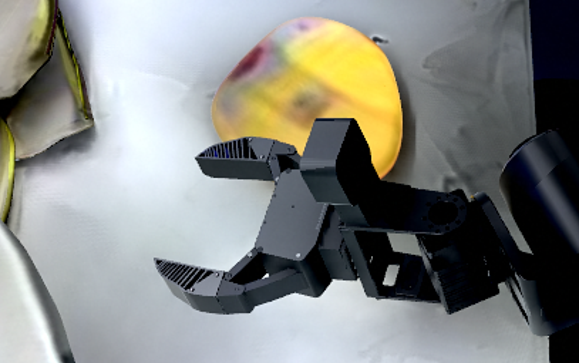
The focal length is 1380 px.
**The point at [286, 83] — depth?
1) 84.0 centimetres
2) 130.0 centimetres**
2

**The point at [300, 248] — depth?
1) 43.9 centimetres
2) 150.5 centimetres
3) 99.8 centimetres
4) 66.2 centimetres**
3

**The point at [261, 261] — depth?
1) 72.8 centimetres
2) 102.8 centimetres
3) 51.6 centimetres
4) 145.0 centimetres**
2

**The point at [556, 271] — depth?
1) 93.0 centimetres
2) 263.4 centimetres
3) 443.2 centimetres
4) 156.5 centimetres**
1

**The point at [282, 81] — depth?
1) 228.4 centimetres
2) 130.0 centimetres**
2

